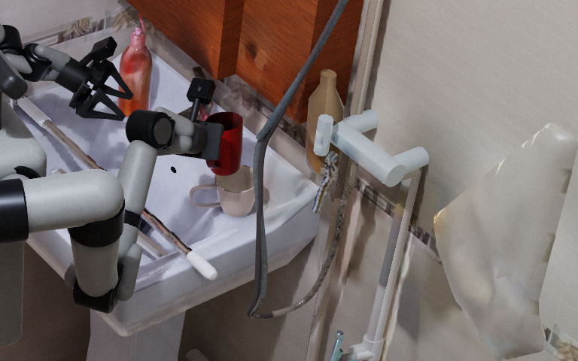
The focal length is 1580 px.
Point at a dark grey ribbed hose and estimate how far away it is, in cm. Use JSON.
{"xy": [279, 110], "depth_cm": 279.4}
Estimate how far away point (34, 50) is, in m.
2.934
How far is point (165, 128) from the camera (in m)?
2.706
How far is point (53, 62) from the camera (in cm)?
295.3
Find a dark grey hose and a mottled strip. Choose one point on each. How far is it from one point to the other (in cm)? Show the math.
Dark grey hose: pixel (323, 36), depth ≈ 271.1 cm
Mottled strip: pixel (325, 186), depth ≈ 279.6 cm
Gap across the image ≈ 25.7 cm
Depth gap = 279.6 − 271.1 = 8.5 cm
Distance = √(gap across the image² + depth gap²) = √(25.7² + 8.5²) = 27.1 cm
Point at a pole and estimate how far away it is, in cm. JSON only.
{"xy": [190, 253], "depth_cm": 291.0}
